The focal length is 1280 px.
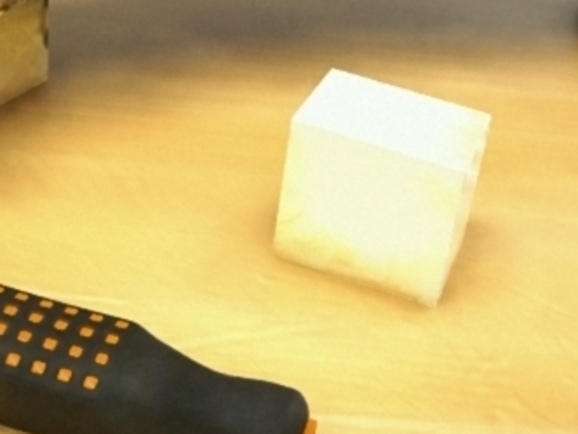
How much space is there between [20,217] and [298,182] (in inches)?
3.33

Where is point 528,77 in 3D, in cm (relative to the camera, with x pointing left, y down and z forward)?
(-10.0, -5.8, 54.9)

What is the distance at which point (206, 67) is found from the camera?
50.3 centimetres

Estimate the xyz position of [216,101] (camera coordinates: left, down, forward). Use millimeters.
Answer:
(27, -42, 477)

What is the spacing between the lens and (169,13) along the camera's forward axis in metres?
0.546

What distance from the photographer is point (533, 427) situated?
33.4 cm

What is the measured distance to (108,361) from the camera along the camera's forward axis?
0.934 feet

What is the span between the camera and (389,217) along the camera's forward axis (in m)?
0.369

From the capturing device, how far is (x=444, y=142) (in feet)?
1.209

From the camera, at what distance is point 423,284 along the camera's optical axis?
374 mm

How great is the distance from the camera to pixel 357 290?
37.9 cm

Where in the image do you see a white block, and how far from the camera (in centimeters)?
(376, 215), 37.0 centimeters
